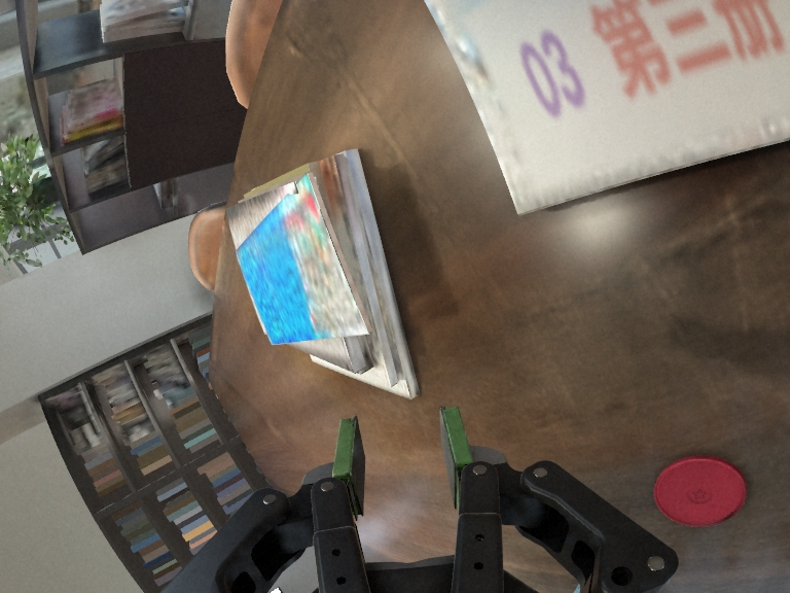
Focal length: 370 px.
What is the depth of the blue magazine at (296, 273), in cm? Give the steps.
Real size: about 14.9 cm
Edges: (272, 210), (321, 339)
Size in the image = sqrt((321 - 272)^2 + (339 - 210)^2) = 138 px
Distance from the camera = focal length * real size / size in the image = 370 * 14.9 / 138 = 39.9 cm
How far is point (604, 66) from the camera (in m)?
0.157
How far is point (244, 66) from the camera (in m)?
0.473
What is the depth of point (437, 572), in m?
0.076
